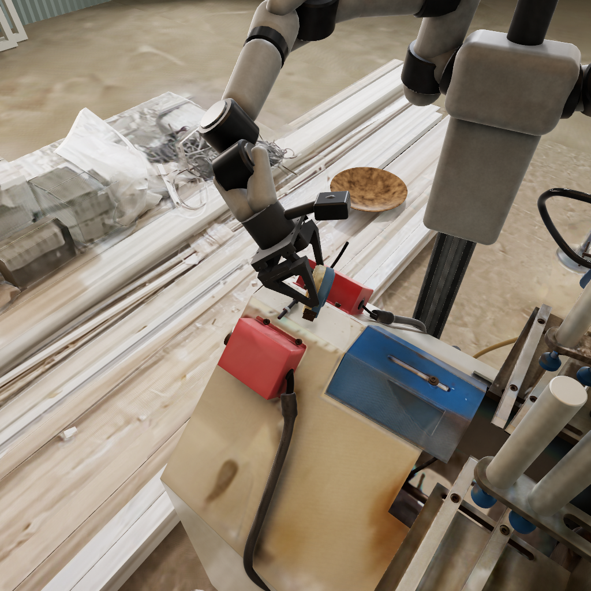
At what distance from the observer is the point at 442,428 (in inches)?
23.75

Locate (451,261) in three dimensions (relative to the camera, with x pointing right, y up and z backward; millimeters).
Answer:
(425, 92, -1287)

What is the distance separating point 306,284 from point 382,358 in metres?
0.152

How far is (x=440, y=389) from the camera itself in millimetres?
622

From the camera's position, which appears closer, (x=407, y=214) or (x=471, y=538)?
(x=471, y=538)

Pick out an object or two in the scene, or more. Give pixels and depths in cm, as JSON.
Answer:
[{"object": "metal guide bar", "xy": [526, 352], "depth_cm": 72.0}, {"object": "tape measure", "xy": [321, 275], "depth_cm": 64.2}]

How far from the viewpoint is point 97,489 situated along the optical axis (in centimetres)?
149.7

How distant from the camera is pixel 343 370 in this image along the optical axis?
25.93 inches

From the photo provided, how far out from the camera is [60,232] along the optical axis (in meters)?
1.965

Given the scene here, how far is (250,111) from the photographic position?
63.9cm

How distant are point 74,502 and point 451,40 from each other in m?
1.589

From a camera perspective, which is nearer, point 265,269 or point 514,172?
point 265,269

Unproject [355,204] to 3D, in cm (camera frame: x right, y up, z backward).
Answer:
(32.5, 49.1, -255.0)

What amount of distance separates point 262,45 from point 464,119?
42.0 centimetres

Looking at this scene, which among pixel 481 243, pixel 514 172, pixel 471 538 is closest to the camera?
pixel 471 538

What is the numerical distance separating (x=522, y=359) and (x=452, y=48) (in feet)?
1.832

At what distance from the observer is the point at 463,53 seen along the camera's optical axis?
0.803 m

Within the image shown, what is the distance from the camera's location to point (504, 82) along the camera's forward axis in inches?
31.34
